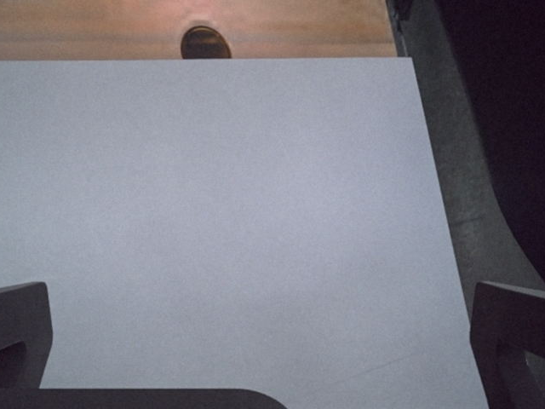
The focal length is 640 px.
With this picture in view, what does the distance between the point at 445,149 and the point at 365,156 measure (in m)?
1.147

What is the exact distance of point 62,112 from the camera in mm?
483

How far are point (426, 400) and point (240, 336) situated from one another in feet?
0.738

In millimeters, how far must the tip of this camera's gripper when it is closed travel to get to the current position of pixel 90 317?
364

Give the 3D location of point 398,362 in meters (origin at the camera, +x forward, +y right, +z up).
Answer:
(0.630, 0.123, -0.154)

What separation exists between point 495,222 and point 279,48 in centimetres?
132.8

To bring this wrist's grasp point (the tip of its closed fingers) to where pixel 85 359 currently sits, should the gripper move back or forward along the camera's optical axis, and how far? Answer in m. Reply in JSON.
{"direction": "forward", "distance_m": 0.327}

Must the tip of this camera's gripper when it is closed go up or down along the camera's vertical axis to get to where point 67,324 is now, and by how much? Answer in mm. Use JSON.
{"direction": "down", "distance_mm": 64}

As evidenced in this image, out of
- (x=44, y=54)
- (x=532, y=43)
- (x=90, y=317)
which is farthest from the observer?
(x=532, y=43)

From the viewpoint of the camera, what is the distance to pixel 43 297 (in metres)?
0.131

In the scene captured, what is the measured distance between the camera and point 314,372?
1.879 feet

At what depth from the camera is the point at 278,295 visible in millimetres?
564

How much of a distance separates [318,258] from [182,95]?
0.193 meters

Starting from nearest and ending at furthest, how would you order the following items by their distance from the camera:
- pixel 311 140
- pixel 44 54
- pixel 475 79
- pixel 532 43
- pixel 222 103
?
pixel 44 54
pixel 222 103
pixel 311 140
pixel 532 43
pixel 475 79

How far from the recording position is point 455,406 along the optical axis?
663 mm

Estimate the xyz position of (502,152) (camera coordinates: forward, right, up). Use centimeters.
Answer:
(175.5, 62.5, 14.0)

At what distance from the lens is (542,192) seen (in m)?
1.698

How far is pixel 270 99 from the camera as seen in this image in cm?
59.5

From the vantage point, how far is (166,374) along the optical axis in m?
0.495

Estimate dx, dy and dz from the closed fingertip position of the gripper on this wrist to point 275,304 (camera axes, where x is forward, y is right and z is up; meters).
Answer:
(0.425, 0.005, -0.065)

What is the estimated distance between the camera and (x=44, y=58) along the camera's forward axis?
50.2 cm

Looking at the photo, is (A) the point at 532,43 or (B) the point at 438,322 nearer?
(B) the point at 438,322

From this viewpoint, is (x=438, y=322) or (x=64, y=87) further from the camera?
(x=438, y=322)

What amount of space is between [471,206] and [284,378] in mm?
1316

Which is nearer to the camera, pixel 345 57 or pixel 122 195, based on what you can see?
pixel 122 195

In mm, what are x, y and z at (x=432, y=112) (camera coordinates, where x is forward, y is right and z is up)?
(1725, 427, 245)

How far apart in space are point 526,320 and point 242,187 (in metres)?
0.459
